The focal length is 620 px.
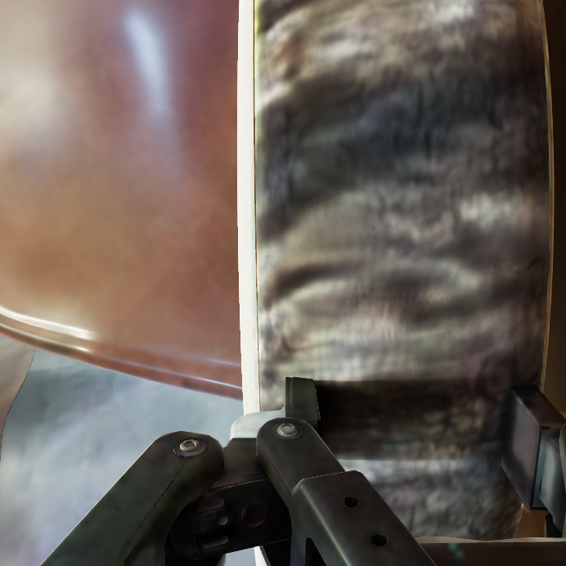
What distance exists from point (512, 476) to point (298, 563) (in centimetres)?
6.9

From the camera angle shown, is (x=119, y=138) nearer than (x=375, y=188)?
No

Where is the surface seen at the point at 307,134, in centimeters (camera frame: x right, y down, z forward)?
(0.6, -3.5, 14.7)

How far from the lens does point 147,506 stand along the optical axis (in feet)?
0.323

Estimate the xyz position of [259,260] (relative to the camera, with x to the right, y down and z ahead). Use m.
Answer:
(-0.006, -0.006, 0.152)

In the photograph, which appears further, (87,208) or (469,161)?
(87,208)

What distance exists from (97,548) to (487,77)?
12.3cm

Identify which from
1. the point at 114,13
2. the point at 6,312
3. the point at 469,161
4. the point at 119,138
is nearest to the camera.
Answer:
the point at 469,161

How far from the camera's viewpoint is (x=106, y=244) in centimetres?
59.2

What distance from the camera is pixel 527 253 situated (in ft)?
0.464

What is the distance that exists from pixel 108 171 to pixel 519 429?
0.506 m

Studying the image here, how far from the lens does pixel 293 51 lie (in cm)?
15.1

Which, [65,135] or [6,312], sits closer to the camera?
[65,135]

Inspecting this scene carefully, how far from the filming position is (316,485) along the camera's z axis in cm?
9.6

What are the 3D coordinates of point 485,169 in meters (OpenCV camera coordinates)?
(0.046, -0.026, 0.139)

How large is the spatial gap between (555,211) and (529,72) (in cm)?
7.2

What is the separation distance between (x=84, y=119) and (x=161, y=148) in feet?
0.248

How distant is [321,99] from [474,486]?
0.336ft

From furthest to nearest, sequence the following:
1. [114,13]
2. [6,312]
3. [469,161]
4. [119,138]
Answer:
[6,312] → [119,138] → [114,13] → [469,161]

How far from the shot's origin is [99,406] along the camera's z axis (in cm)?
98.7

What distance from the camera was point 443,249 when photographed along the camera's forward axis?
0.141 meters

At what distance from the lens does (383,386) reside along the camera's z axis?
0.147 meters

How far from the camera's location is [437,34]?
143 mm
